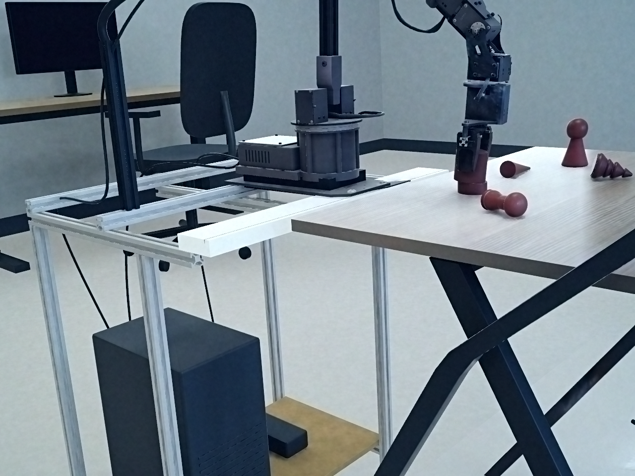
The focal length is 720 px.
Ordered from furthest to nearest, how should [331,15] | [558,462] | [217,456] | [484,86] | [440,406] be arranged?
[217,456], [331,15], [484,86], [440,406], [558,462]

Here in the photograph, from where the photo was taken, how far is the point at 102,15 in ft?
3.08

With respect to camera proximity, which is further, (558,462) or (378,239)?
(378,239)

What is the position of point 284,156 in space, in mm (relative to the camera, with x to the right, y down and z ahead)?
(-49, -120, 1070)

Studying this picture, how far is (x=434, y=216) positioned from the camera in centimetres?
83.4

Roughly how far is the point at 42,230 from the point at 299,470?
61.9 centimetres

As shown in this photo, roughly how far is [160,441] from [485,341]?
1.734 ft

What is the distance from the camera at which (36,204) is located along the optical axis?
1121mm

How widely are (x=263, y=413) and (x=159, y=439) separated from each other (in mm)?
220

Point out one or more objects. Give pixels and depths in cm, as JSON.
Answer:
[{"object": "red knobbed rod", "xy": [518, 203], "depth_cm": 79.5}, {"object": "red cone", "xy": [506, 167], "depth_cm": 102.9}, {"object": "dark red toy", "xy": [604, 167], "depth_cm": 97.3}]

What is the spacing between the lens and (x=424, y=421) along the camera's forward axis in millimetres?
760

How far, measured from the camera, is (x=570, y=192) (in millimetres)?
918

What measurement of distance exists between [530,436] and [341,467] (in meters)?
0.69

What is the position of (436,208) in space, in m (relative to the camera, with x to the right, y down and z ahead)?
(0.144, -0.035, 0.869)

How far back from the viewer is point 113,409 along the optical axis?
1216mm

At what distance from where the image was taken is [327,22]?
1.01 m

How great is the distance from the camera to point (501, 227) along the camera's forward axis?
0.77m

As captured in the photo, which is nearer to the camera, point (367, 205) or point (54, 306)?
point (367, 205)
